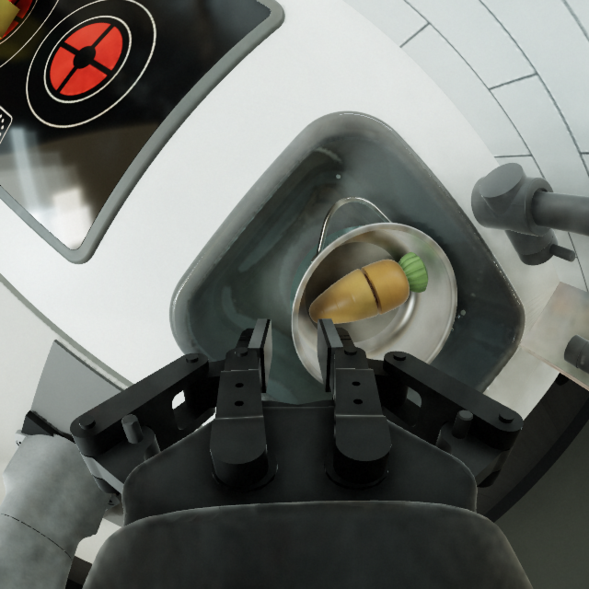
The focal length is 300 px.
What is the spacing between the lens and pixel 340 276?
23.5 centimetres

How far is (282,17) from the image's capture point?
0.122 metres

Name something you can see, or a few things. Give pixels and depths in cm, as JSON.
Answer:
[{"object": "faucet", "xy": [498, 202], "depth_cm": 14.2}, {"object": "toy carrot", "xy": [340, 300], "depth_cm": 20.7}, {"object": "tap lever", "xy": [533, 260], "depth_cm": 15.6}, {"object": "tap spout", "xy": [574, 215], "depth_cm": 10.0}]

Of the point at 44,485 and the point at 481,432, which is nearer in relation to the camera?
the point at 481,432

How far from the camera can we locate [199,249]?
0.157 m

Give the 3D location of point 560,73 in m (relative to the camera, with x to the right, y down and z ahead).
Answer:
(0.118, -0.098, 0.072)

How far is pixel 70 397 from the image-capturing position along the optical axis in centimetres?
28.8

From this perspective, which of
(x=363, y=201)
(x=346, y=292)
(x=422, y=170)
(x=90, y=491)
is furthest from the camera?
(x=90, y=491)

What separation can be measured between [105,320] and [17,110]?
0.151 m

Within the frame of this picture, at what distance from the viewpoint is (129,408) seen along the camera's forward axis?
0.077 metres

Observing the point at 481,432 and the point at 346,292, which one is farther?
the point at 346,292

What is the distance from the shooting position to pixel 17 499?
0.185m

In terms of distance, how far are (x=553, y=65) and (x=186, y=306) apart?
223 mm

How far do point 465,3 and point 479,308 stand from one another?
0.234 meters

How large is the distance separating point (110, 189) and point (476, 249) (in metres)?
0.227

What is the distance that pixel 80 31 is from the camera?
0.101 meters

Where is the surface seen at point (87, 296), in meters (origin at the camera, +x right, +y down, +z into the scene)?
(-0.123, 0.001, 0.153)

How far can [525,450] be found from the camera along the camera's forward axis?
4.068 ft
